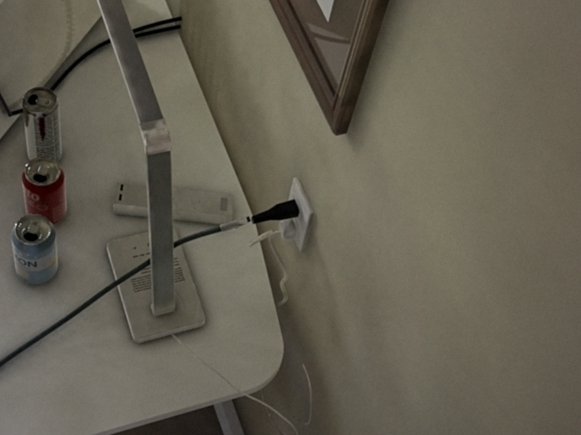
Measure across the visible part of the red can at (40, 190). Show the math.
Actual size ≈ 6.4 cm
Edge pixels: (23, 192), (65, 189)
Apparent size = sqrt((65 - 23)^2 + (192 - 189)^2) = 42 px
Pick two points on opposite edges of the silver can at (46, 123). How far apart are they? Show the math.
Actual size ≈ 5.6 cm
Edge pixels: (24, 125), (59, 123)
Apparent size = sqrt((59 - 24)^2 + (125 - 123)^2) = 35 px
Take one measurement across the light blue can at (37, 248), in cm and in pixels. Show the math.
Actual size ≈ 6.6 cm
Edge pixels: (12, 250), (56, 247)
Apparent size = sqrt((56 - 12)^2 + (250 - 247)^2) = 44 px
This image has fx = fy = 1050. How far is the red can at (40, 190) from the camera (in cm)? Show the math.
Depth = focal length * actual size / apparent size = 1050 * 6.4 / 42 = 160.0 cm
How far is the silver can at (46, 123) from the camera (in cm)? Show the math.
Depth = focal length * actual size / apparent size = 1050 * 5.6 / 35 = 168.0 cm
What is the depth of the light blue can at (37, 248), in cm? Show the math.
Depth = focal length * actual size / apparent size = 1050 * 6.6 / 44 = 157.5 cm
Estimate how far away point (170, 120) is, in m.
1.90
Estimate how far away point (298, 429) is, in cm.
187.7
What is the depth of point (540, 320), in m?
0.99
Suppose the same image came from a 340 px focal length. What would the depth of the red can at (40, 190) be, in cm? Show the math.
Depth = focal length * actual size / apparent size = 340 * 6.4 / 42 = 51.8 cm
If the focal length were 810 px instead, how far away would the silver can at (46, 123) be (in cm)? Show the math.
Depth = focal length * actual size / apparent size = 810 * 5.6 / 35 = 129.6 cm
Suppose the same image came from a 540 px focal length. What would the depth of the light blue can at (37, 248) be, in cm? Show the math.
Depth = focal length * actual size / apparent size = 540 * 6.6 / 44 = 81.0 cm
